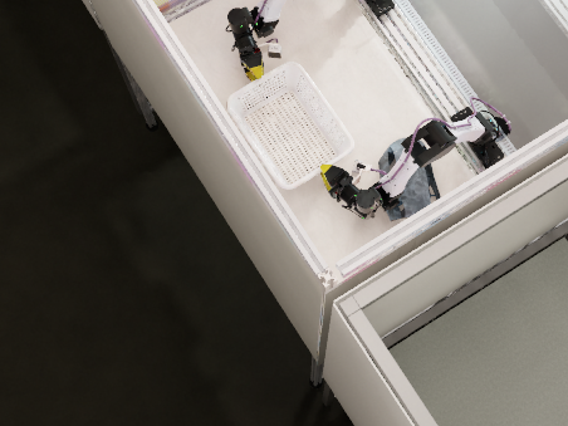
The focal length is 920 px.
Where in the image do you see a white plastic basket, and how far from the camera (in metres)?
[279,177], 2.780 metres

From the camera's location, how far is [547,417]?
261.5 centimetres

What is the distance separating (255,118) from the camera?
290.5 centimetres

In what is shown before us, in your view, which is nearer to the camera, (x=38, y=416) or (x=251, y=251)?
(x=251, y=251)

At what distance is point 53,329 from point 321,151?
1.320 meters

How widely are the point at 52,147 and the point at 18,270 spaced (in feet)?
1.671

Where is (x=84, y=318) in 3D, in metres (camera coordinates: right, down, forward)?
(-0.749, 0.398, 3.505)

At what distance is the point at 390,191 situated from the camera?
2654mm

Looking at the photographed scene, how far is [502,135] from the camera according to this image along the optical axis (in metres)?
2.881

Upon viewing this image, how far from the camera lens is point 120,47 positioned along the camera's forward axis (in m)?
2.850

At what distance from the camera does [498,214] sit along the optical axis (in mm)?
1758

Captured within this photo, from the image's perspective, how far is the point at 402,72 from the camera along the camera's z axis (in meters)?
2.947

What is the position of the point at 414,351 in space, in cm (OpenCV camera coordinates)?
(38.1, 40.5, 268.1)

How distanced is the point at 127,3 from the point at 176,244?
161.3cm

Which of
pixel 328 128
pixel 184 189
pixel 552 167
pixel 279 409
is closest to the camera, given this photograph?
pixel 552 167

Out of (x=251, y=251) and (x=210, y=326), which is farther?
(x=210, y=326)

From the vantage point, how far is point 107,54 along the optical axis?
382.8 centimetres

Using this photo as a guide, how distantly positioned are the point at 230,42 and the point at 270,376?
123.7 centimetres
